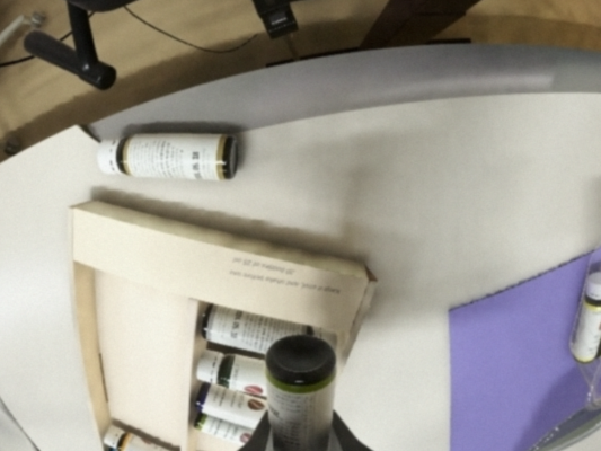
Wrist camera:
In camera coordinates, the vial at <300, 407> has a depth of 3.6 inches.
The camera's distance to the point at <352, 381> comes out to 8.4 inches.
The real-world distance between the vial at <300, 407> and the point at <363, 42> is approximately 29.8 inches.
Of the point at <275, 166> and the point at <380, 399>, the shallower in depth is the point at <275, 166>.
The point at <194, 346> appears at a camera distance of 7.1 inches.
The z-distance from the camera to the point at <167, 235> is 6.3 inches.
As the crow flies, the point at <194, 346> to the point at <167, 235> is 2.8 inches.
